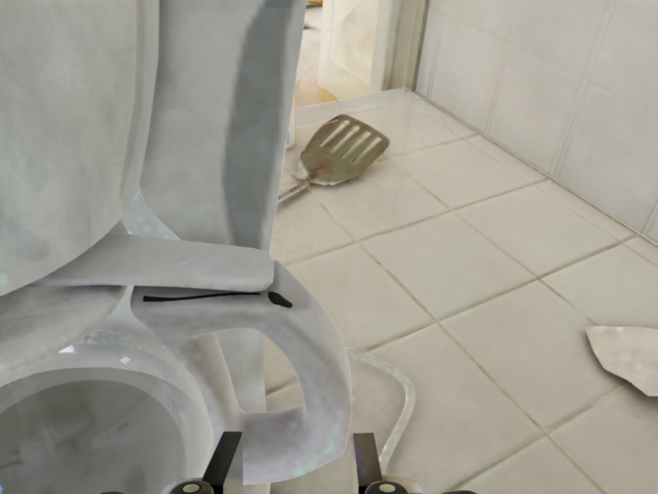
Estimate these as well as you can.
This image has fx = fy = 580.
(1) Depth estimate for point (209, 216), please.
Solution: 23.1 centimetres.
(2) Estimate the real-world distance between point (565, 47) and the slotted turner near (337, 169).
Solution: 25.3 centimetres.
(3) quick q: the slotted turner near (337, 169) under 26 centimetres from the cam? Write 1 for yes and 0 for no.
Solution: 0
(4) Tell me the distance from the viewpoint to the white power cord near (407, 410).
Solution: 34.5 centimetres.
